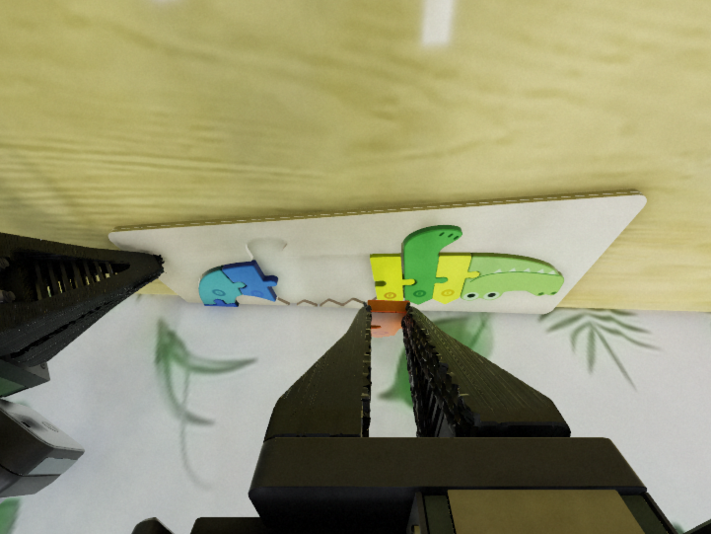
**Depth comparison between the point at (x=92, y=95) and the wooden crocodile puzzle board located at (x=315, y=252): which is farther?**
wooden crocodile puzzle board located at (x=315, y=252)

**How much distance separates the camera from the point at (x=0, y=317), in centimetres? Number only.**
12.9

**Where along the depth axis is the point at (x=128, y=128), counting from the camera, in centimetres? Number only.**
12.9

**Who is nearer to the camera, the point at (x=449, y=165) or the point at (x=79, y=318)?**
point at (x=449, y=165)

**Between the point at (x=346, y=257) and the point at (x=194, y=198), which is at greater depth?**
point at (x=346, y=257)

